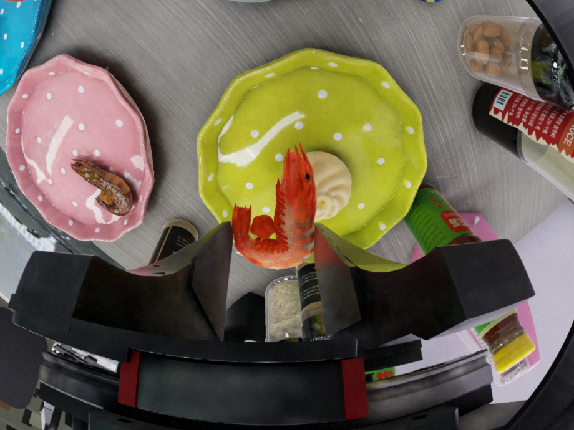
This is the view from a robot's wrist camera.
### Tell me the distance from the camera to the spot at pixel x=166, y=206.
Approx. 9.3 inches

### Tell me the distance from the viewpoint to the orange-red shrimp at x=300, y=205.
Approx. 5.1 inches

### farther from camera: the spot at pixel x=309, y=100 or the spot at pixel x=276, y=266?
The spot at pixel x=309, y=100

### depth of the brown shrimp at x=113, y=185
Approx. 7.4 inches

